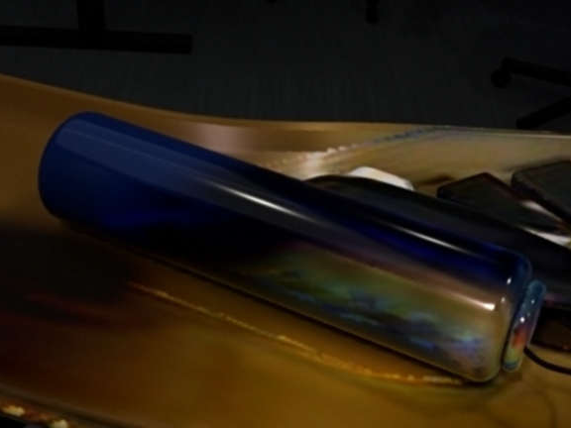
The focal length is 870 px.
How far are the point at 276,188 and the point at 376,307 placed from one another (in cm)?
11.0

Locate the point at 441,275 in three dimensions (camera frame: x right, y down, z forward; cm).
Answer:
(9.9, 3.9, 55.0)

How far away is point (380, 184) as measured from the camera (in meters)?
0.701

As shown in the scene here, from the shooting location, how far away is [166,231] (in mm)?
620

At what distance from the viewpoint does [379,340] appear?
584mm

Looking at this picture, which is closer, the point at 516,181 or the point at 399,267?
the point at 399,267

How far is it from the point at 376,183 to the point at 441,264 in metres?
0.161

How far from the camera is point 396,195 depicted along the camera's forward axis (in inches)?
27.04

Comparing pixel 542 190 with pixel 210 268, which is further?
pixel 542 190

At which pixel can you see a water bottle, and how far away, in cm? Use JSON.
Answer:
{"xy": [218, 207], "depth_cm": 60.4}

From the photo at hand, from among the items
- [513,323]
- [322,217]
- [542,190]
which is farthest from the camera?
[542,190]

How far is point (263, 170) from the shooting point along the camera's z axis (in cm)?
62.7

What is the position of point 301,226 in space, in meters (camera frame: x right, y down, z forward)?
(0.011, 0.008, 0.584)

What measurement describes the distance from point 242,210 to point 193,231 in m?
0.039

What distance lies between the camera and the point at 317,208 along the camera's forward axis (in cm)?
59.1

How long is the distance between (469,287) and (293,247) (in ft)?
0.388

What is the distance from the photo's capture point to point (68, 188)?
648 millimetres

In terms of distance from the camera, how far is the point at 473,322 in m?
0.539
